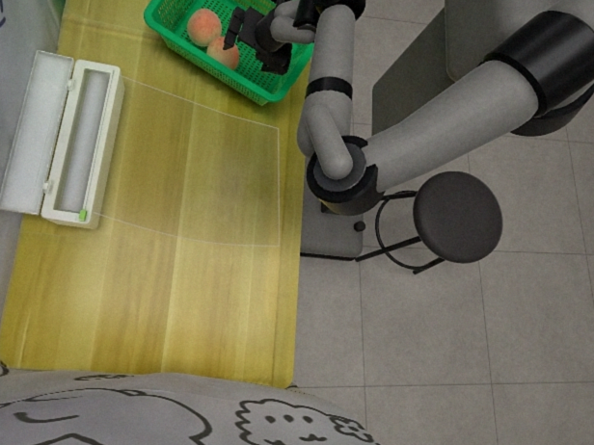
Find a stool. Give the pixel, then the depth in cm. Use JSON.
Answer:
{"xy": [470, 232], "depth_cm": 133.1}

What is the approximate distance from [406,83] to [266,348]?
0.609 meters

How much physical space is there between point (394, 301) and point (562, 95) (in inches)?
55.20

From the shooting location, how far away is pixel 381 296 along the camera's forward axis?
5.591 feet

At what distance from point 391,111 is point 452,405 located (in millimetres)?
1451

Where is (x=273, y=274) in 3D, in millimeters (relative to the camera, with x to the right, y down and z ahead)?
(-57, 117, 824)

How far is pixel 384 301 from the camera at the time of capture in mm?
1703

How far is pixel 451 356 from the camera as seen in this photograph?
1.746m

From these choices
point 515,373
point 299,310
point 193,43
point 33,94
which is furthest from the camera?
point 515,373

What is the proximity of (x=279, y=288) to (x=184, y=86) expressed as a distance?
0.528 metres

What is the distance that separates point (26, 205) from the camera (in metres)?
0.631

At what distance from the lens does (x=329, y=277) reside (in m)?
1.648

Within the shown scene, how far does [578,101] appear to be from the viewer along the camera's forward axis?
0.482 metres

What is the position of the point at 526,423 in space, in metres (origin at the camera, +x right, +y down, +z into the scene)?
(0.996, 0.894, 1.788)

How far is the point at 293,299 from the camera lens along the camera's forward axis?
0.827 metres

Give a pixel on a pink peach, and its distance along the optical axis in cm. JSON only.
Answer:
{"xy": [202, 25], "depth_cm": 80.5}

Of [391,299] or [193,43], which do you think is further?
[391,299]

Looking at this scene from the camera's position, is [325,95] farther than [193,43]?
No

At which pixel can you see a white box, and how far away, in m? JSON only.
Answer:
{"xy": [26, 188], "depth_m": 0.636}

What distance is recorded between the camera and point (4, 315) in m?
0.643
